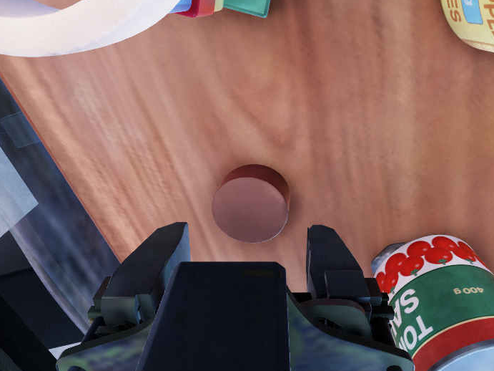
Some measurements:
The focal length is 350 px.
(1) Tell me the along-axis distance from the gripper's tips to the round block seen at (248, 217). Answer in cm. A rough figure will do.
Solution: 3 cm
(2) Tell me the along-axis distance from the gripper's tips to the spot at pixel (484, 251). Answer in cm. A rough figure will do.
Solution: 5 cm
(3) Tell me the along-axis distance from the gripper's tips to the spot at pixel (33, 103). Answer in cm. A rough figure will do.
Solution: 5 cm
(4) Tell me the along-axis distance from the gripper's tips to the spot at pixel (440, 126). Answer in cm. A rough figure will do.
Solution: 5 cm
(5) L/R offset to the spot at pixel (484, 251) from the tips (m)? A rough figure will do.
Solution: 0.14 m to the right
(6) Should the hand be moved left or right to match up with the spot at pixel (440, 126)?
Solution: right
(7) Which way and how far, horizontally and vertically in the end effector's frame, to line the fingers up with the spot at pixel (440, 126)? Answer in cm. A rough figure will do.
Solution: 10 cm to the right / 4 cm up
